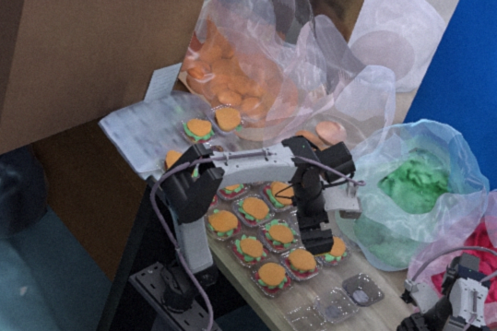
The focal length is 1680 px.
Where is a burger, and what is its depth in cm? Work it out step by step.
Pixel: (268, 276)
Edge pixels: (264, 264), (280, 289)
Size in pixels = sqrt((280 - 264)**2 + (289 - 264)**2) = 30 px
Real size ~ 6.5 cm
Depth = focal length * real size / size in pixels = 1680 * 6.5 / 30 = 364.0 cm
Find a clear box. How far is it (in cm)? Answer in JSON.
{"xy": [341, 310], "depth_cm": 357.2}
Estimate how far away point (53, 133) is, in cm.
365.3
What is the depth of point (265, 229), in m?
3.637
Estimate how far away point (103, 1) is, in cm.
340.4
